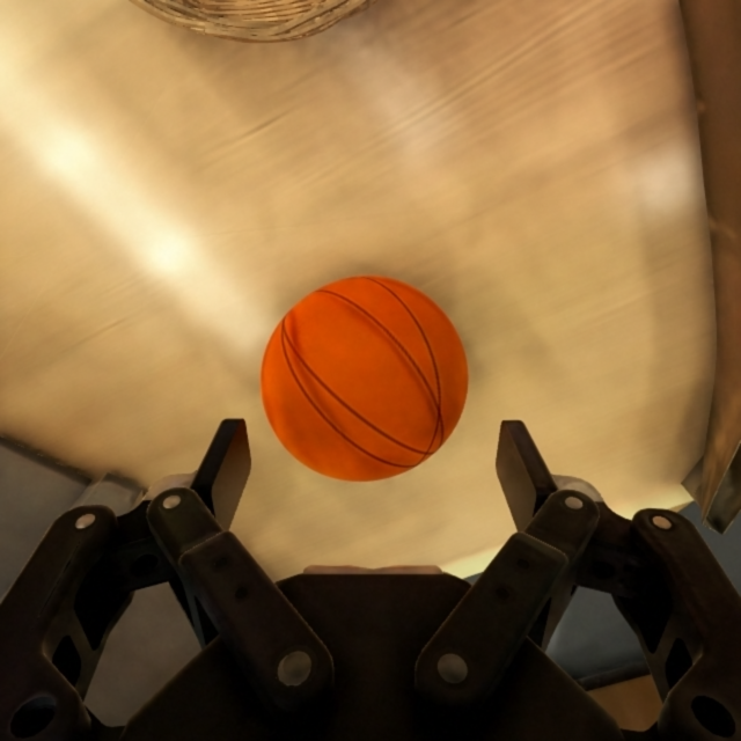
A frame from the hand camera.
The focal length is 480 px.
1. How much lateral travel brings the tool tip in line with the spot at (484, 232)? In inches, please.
right: 2.1
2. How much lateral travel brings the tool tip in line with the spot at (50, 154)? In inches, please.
left: 5.5
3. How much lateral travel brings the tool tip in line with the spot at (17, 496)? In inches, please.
left: 7.2
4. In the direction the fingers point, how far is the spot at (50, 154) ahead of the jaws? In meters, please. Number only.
0.079
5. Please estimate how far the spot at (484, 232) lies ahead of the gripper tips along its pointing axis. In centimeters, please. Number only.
7.9
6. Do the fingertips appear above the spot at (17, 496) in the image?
Yes.
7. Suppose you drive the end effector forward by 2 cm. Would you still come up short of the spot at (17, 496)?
Yes.
